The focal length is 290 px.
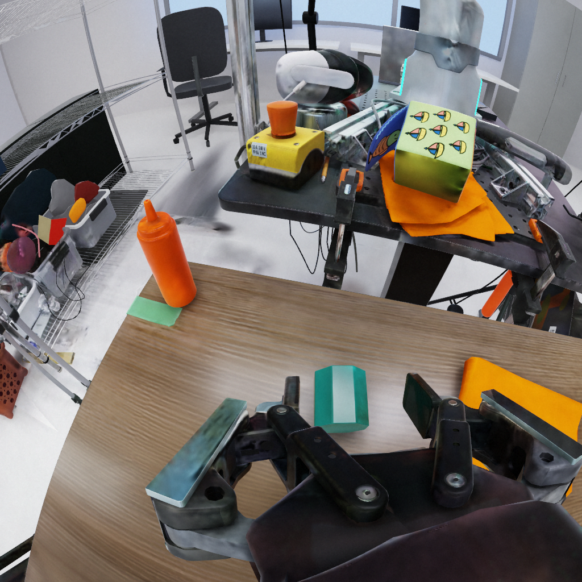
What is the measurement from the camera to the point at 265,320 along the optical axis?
261 millimetres

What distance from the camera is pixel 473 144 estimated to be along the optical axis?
8.80 inches

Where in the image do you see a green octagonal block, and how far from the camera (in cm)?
[334,416], 17.2 cm

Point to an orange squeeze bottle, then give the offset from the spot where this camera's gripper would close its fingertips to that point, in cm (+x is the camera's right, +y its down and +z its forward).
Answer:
(157,246), offset (-14.0, -9.1, 4.9)

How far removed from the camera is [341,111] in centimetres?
42.9

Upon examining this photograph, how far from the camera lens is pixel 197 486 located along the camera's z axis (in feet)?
0.206

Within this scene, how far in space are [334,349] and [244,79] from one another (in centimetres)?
38.0

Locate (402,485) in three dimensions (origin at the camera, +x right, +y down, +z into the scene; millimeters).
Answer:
(32, 56, 66)

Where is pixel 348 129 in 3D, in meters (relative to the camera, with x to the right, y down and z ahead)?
(0.077, -0.219, 0.348)

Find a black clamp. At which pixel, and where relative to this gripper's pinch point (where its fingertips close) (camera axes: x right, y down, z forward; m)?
[523, 311], offset (0.262, -0.029, 0.129)

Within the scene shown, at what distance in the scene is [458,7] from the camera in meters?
0.234

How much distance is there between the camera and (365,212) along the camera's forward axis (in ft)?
1.026

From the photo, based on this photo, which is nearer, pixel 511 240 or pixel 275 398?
pixel 275 398

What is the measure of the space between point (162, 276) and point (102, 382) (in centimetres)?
11.6

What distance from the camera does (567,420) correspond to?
0.163 m

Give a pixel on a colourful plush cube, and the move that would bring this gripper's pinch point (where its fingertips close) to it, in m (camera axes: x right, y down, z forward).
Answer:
[439,157], offset (0.104, -0.182, 0.071)

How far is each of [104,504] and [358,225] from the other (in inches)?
14.31

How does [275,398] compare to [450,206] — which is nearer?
[275,398]

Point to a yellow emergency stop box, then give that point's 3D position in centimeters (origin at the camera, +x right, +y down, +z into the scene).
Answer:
(293,167), at (0.3, -14.3, 31.6)

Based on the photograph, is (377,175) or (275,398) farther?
(377,175)

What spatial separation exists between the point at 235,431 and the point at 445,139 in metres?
0.294

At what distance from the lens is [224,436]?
85 millimetres
